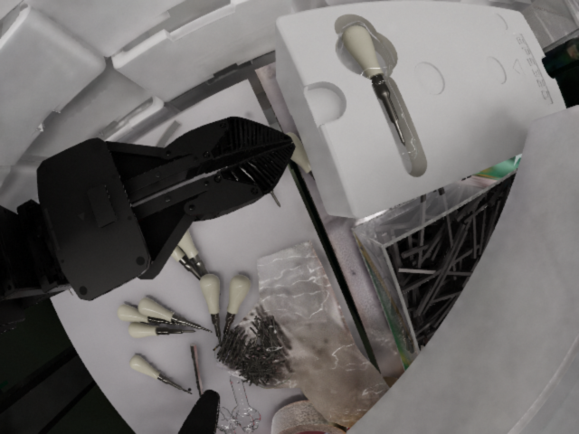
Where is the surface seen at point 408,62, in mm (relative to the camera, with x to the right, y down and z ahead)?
(92, -119, 162)

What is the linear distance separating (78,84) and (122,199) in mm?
157

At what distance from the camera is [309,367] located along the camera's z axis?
0.933ft

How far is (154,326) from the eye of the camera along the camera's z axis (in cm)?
28.9

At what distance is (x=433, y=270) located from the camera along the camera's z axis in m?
0.233

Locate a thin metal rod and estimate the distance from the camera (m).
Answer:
(198, 381), 0.296 m

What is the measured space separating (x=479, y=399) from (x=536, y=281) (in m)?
0.073

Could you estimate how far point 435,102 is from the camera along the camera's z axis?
0.539 ft

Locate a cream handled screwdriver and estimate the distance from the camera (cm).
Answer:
[131, 316], 27.9 cm

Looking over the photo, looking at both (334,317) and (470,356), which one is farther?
(334,317)

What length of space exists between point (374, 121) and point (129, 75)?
0.695 ft

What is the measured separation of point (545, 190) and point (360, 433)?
227 mm

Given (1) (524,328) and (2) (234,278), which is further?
(2) (234,278)

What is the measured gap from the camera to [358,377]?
253mm

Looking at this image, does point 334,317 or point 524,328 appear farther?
point 334,317

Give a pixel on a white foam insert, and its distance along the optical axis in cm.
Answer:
[379,117], 16.4 cm

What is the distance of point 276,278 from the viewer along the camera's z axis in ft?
0.940

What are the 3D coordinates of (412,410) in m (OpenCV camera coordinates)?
(0.083, 0.131, 0.128)

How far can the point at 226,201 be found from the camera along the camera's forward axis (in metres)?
0.153

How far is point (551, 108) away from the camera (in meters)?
0.167
